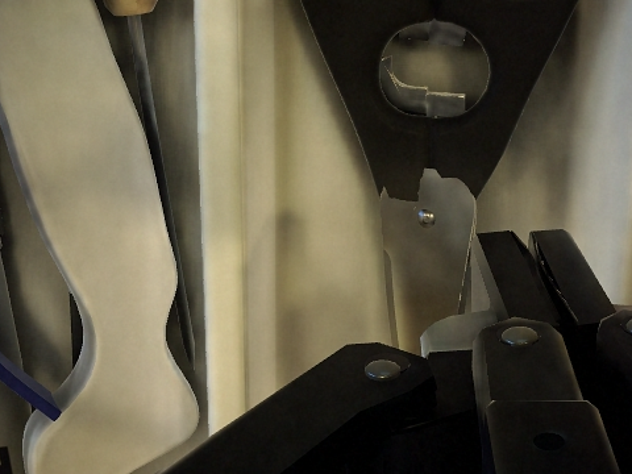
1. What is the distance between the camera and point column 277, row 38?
It's roughly 24.8 cm from the lens.
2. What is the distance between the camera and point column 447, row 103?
It's roughly 24.4 cm from the lens.
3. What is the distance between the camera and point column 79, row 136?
It's roughly 23.5 cm from the lens.
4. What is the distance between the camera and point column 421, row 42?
It's roughly 25.1 cm from the lens.
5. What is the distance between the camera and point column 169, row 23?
It's roughly 25.1 cm from the lens.
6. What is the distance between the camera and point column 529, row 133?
It's roughly 25.7 cm from the lens.
